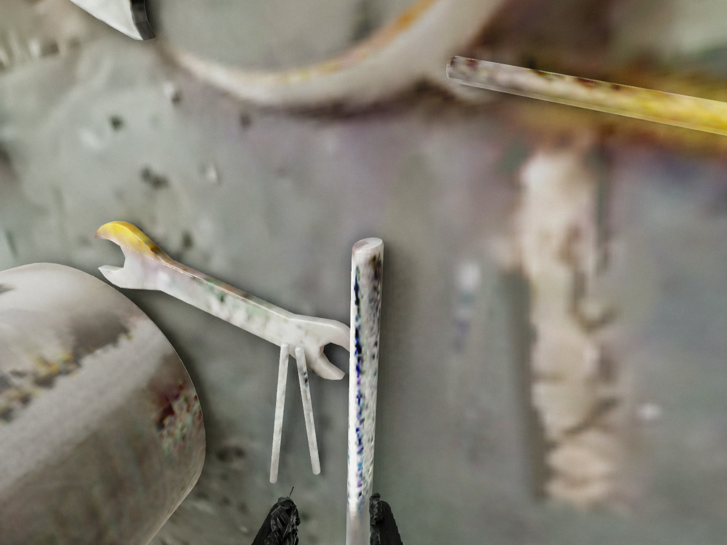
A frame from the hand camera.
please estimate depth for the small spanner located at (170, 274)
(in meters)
0.121 m.
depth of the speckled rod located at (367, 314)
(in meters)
0.096 m.
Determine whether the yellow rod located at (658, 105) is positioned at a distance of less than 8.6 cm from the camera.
Yes.
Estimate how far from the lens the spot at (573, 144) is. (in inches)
3.2 in.
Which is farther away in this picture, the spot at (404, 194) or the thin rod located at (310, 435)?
The thin rod located at (310, 435).
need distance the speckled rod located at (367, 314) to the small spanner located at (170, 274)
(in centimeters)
6.5 cm.
